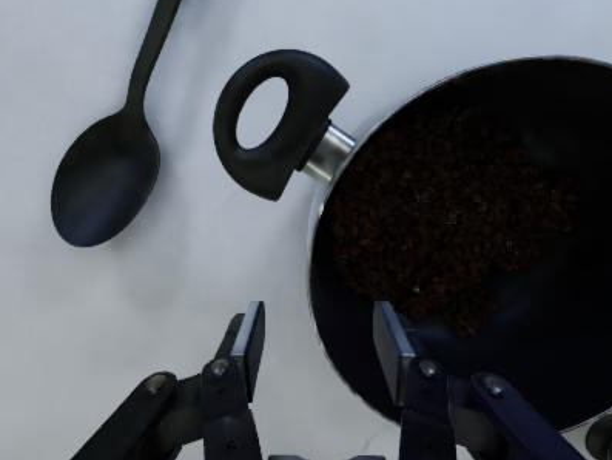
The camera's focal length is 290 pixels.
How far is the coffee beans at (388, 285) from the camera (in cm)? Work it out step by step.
Physical size ≈ 3.6 cm
Endpoints: (370, 295), (403, 278)
Apparent size = √((403 − 370)² + (295 − 278)²) = 37 px
Depth = focal length × physical size ÷ apparent size = 290 × 3.6 ÷ 37 = 28.2 cm
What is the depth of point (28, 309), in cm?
29.0
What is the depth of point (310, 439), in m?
0.324
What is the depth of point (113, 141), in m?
0.252
